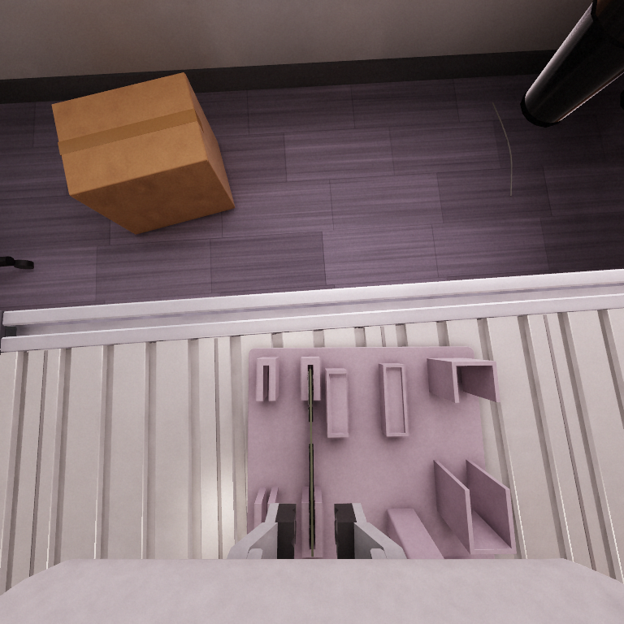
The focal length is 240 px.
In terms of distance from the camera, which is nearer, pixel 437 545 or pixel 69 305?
pixel 437 545

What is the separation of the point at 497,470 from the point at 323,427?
162 mm

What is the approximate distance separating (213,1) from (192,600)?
1.47 meters

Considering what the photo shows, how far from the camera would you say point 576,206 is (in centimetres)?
110.9

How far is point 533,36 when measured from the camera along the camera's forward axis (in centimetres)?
103.8

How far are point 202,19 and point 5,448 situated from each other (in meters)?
1.41

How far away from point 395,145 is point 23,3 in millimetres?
1446

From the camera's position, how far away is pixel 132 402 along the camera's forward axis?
0.734ft

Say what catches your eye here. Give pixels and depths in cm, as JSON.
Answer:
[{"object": "carton", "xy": [114, 145], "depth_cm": 79.8}, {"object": "memory module", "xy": [310, 450], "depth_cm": 18.5}]

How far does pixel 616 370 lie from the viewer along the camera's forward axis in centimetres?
23.4

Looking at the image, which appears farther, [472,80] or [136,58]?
[472,80]

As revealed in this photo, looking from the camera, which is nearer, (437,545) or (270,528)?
(270,528)

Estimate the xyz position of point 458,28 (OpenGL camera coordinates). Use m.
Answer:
(0.600, 1.163, -0.989)

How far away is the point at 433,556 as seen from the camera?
0.530 ft

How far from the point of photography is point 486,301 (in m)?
0.25

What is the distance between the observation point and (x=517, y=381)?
0.23m

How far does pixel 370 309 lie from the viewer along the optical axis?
0.25m

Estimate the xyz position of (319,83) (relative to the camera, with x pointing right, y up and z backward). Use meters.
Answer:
(0.037, 1.090, -1.151)
